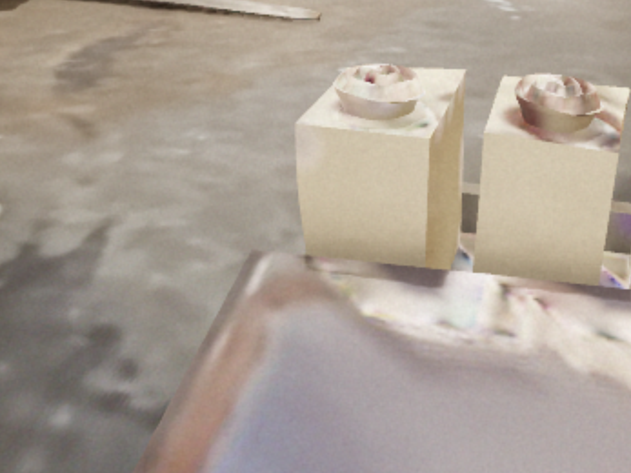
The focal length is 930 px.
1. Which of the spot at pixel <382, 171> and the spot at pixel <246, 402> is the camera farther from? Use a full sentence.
Comparing the spot at pixel <382, 171> with the spot at pixel <246, 402>, the object at greater depth is the spot at pixel <382, 171>.
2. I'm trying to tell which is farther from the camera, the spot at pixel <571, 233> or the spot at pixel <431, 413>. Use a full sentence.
From the camera's viewpoint, the farther of the spot at pixel <571, 233> and the spot at pixel <431, 413> is the spot at pixel <571, 233>.
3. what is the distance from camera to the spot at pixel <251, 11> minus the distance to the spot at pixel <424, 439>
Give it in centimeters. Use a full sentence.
Compared with the spot at pixel <424, 439>, the spot at pixel <251, 11> is farther from the lens by 40.9 centimetres.
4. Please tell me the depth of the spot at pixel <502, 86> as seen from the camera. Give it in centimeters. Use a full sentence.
In this image, the depth of the spot at pixel <502, 86> is roughly 30.2 centimetres.
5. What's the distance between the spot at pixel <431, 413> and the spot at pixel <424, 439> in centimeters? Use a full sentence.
The estimated distance from the spot at pixel <424, 439> to the spot at pixel <431, 413> is 0.9 centimetres.
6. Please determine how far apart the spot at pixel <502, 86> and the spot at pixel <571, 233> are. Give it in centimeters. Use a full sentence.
In the real scene, the spot at pixel <502, 86> and the spot at pixel <571, 233> are separated by 5.9 centimetres, point to point.
